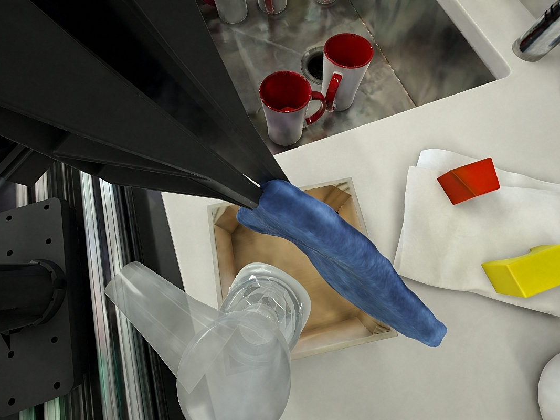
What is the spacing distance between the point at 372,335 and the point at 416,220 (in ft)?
0.397

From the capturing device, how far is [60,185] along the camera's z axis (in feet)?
0.991

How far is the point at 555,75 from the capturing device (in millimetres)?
285

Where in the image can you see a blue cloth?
(383, 301)

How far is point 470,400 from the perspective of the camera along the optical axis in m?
0.198

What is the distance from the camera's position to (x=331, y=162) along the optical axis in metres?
0.264

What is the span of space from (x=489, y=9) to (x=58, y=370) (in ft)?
2.321

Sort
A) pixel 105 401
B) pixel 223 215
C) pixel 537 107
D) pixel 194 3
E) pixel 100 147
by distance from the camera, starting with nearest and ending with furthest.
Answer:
pixel 194 3, pixel 100 147, pixel 223 215, pixel 105 401, pixel 537 107

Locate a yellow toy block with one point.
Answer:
(524,281)

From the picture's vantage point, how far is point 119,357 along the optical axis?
0.232 meters

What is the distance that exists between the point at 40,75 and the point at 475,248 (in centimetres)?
30.4

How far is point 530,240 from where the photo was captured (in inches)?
8.20

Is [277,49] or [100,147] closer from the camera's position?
[100,147]

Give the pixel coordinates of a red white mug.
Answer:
(284, 133)

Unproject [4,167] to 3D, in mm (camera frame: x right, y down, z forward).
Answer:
(-90, -14, 75)

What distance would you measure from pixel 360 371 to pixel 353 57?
1.703 ft

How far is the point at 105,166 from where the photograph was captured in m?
0.091

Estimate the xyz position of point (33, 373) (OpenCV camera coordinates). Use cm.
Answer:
(-22.9, 15.3, 21.2)

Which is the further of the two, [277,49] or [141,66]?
[277,49]

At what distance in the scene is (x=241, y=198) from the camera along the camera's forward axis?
86 millimetres
